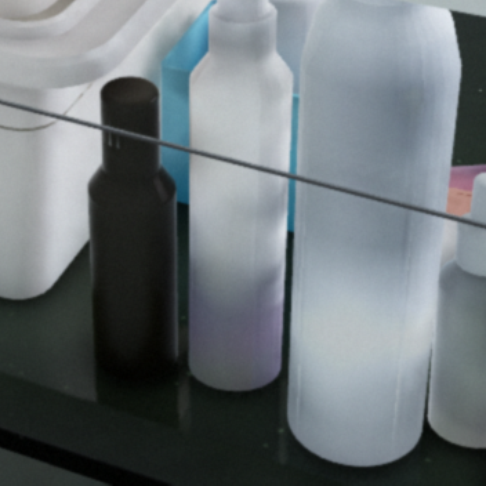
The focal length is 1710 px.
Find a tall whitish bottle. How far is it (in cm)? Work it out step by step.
Pixel: (372, 300)
Endpoints: (291, 319), (431, 335)
Size in pixels = sqrt((431 - 291)^2 + (335 - 319)^2) = 141 px
Physical size: about 5.1 cm
Depth = focal length * physical size / size in pixels = 1710 * 5.1 / 141 = 61.9 cm
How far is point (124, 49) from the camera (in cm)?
65.6
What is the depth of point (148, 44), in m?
0.77
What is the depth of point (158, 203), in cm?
65.7
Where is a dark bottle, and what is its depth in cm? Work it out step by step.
Pixel: (141, 304)
Endpoints: (90, 259), (176, 258)
Size in pixels = sqrt((176 - 90)^2 + (259 - 258)^2) = 86 px
Physical size: about 3.4 cm
Depth = focal length * physical size / size in pixels = 1710 * 3.4 / 86 = 67.6 cm
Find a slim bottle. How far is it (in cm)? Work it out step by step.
Pixel: (225, 326)
Endpoints: (189, 271), (284, 271)
Size in pixels = 284 - 189 = 95 px
Physical size: about 3.7 cm
Depth = focal length * physical size / size in pixels = 1710 * 3.7 / 95 = 66.6 cm
